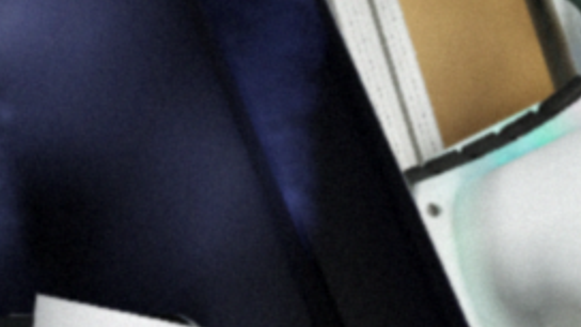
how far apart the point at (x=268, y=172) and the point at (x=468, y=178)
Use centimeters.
20 cm.
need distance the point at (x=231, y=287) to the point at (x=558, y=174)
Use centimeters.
18 cm.
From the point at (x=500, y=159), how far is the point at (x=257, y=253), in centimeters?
21 cm.
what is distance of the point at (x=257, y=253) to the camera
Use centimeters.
33 cm.
